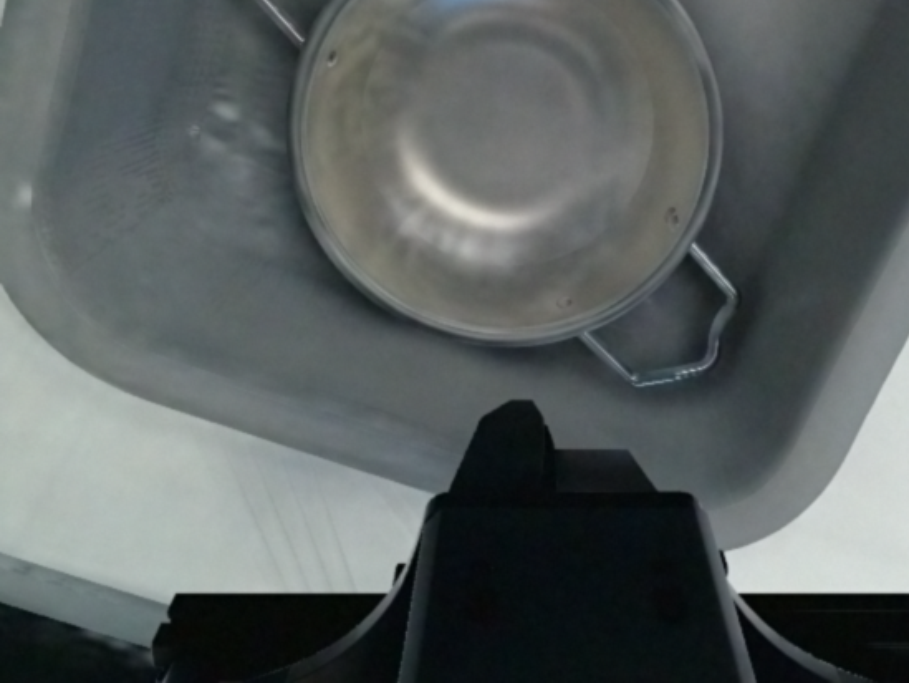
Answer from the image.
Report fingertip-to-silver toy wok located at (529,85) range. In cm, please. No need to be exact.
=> 12 cm from the fingertips.
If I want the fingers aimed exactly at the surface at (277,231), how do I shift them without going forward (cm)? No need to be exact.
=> Jog 7 cm left and 1 cm up.
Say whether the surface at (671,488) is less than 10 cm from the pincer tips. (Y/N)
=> Y.
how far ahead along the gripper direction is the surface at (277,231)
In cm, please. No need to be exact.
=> 10 cm forward.
